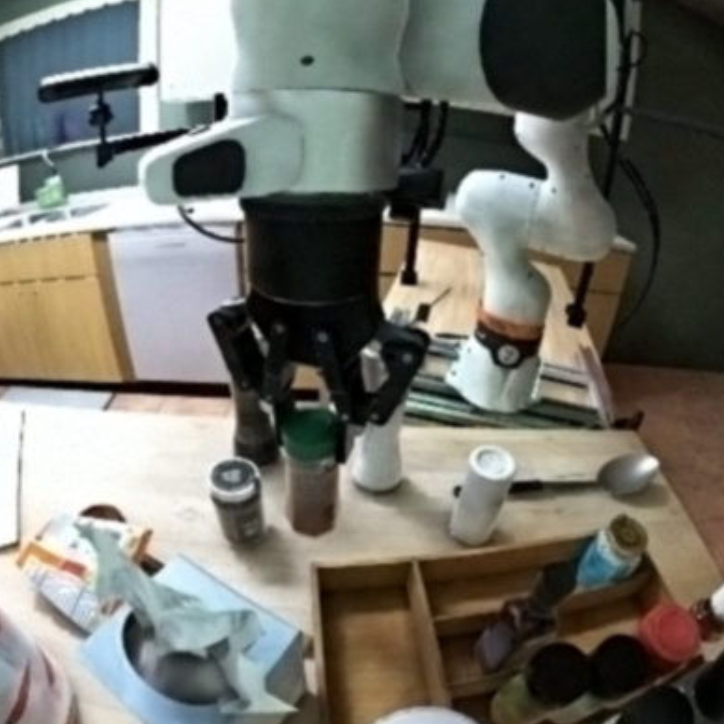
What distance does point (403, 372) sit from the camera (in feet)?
0.802

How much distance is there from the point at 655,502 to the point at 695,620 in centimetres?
31.2

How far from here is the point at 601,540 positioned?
1.275ft

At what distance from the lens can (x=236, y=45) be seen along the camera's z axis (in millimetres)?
168

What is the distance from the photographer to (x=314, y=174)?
18.0 centimetres

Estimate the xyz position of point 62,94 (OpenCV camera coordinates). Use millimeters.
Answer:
(-395, -366, 433)

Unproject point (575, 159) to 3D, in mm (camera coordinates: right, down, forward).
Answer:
(301, -287, 541)

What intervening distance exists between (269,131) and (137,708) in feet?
1.024

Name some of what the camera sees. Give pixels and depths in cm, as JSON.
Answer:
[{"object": "silver spoon", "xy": [642, 467], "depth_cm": 54.5}, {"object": "white shaker container", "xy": [476, 519], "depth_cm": 44.0}, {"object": "spice bottle", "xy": [312, 484], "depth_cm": 30.3}, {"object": "blue tissue box", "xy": [172, 708], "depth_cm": 19.0}]

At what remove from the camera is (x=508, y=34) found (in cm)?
16.5

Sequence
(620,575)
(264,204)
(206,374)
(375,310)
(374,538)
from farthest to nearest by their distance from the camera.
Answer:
1. (206,374)
2. (374,538)
3. (620,575)
4. (375,310)
5. (264,204)

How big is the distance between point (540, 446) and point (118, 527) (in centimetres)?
56.3

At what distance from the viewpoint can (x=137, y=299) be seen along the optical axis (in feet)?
6.102

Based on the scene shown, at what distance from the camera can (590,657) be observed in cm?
24.7

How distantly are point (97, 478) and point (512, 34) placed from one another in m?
0.615

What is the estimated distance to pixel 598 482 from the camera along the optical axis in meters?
0.548

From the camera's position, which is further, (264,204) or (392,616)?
(392,616)

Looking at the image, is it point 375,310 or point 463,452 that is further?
point 463,452
